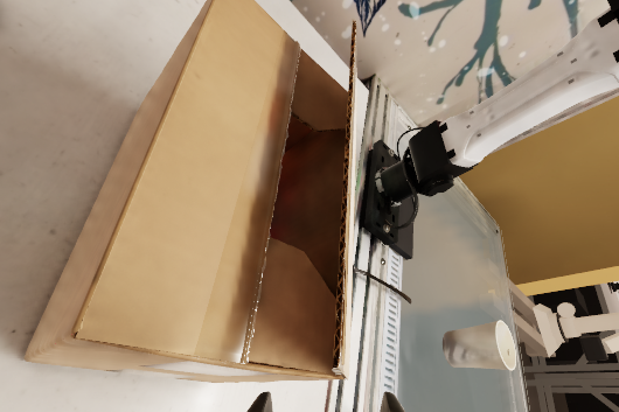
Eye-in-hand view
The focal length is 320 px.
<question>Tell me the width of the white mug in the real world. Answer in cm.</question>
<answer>6.9 cm</answer>
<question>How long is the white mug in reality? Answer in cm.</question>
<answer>12.2 cm</answer>
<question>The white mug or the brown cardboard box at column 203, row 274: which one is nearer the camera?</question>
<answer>the brown cardboard box</answer>
